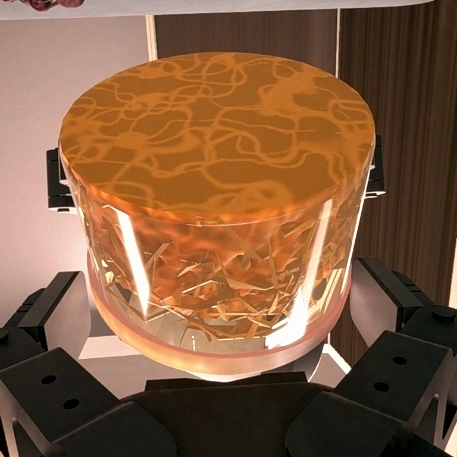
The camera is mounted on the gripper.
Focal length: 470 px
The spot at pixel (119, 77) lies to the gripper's left.
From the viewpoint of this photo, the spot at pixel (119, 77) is fourteen centimetres away.
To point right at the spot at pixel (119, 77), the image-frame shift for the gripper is up.
